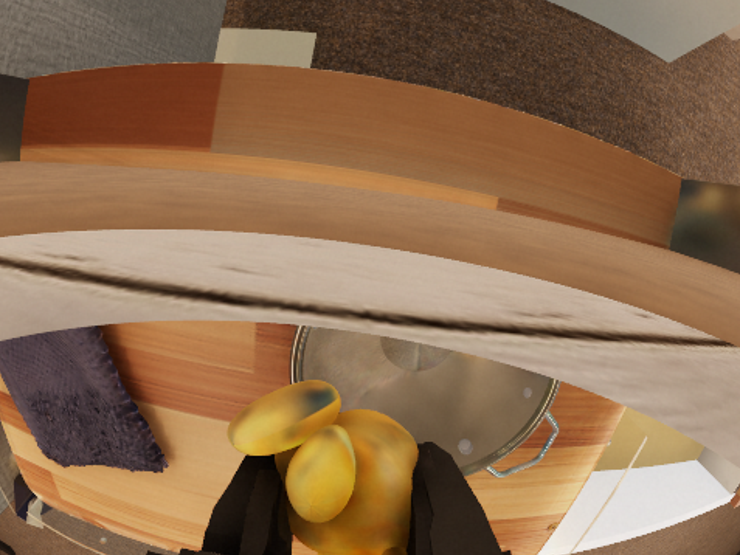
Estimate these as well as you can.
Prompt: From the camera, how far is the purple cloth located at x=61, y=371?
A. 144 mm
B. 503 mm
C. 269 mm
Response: A.

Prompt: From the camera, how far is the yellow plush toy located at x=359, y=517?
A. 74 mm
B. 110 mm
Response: A.

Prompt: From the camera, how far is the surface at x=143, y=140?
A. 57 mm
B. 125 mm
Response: B.

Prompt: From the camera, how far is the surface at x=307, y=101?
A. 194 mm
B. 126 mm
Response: B.

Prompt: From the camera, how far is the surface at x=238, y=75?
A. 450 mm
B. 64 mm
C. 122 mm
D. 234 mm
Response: C.

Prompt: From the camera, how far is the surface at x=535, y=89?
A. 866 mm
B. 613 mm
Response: B.

